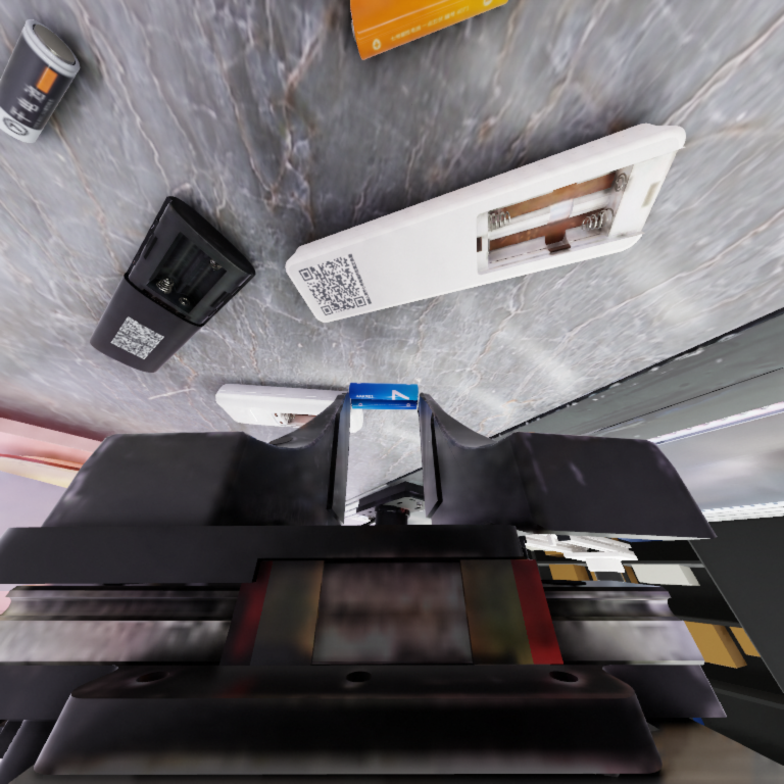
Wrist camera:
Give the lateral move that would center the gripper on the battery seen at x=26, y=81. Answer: Left 116 millimetres
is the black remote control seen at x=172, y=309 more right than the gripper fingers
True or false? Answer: False
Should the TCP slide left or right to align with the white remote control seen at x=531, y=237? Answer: Right
